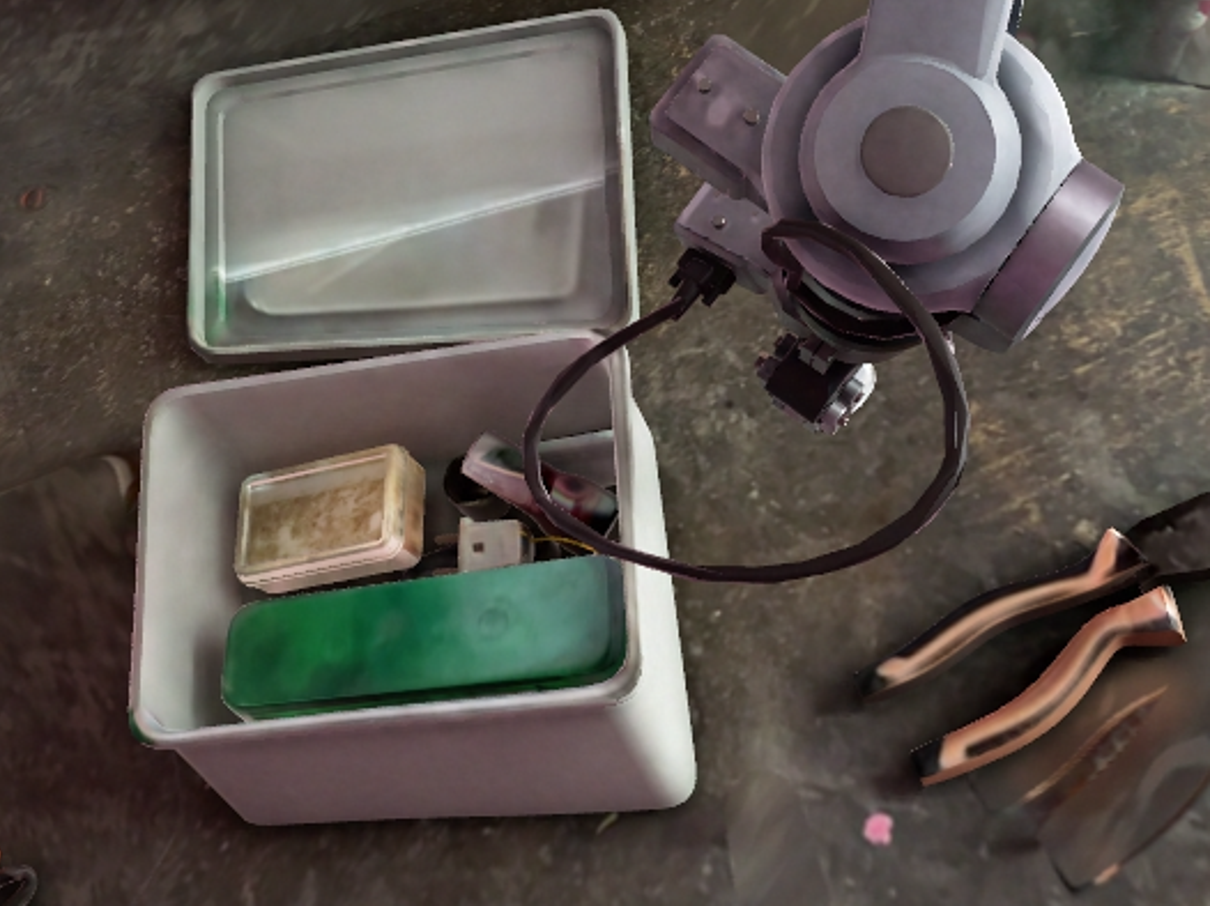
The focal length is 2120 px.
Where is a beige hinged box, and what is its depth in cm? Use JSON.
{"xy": [355, 495], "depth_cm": 106.8}
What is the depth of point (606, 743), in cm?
95.8
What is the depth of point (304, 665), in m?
1.016
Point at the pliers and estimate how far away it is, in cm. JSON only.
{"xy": [1105, 571], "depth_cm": 94.3}
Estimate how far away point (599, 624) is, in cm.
97.2
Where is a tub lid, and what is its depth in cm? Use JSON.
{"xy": [442, 157], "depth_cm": 119.7}
